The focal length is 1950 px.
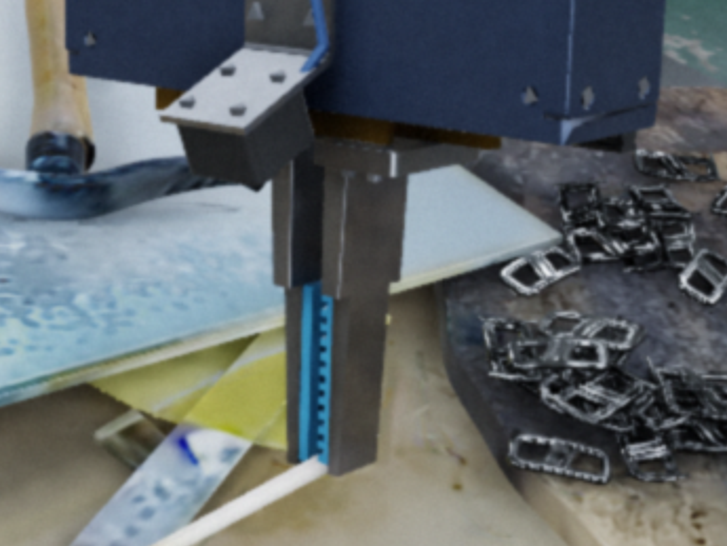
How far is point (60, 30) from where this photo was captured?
2.491 ft

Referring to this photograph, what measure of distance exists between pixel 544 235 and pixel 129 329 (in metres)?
0.198

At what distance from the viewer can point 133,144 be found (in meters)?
0.743

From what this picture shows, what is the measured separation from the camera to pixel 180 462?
2.101 feet

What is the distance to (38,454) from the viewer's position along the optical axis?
64.4cm

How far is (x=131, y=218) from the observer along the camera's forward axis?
69.4 centimetres

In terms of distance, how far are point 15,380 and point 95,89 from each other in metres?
0.214

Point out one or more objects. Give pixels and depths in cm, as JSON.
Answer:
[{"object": "thin white stick", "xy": [249, 502], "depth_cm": 49.8}]

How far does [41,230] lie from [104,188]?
0.026 m

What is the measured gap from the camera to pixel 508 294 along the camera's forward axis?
735mm

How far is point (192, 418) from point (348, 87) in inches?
8.39

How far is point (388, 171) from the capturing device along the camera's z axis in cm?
47.5

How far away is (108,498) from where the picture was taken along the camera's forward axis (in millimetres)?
631

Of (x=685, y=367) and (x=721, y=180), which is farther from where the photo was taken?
(x=721, y=180)

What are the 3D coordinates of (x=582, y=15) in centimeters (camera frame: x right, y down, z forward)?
(4.9, -5.7, 43.7)

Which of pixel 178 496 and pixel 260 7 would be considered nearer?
pixel 260 7

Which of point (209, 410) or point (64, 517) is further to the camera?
point (209, 410)

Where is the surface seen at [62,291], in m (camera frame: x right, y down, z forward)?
(-0.099, 0.006, 0.640)
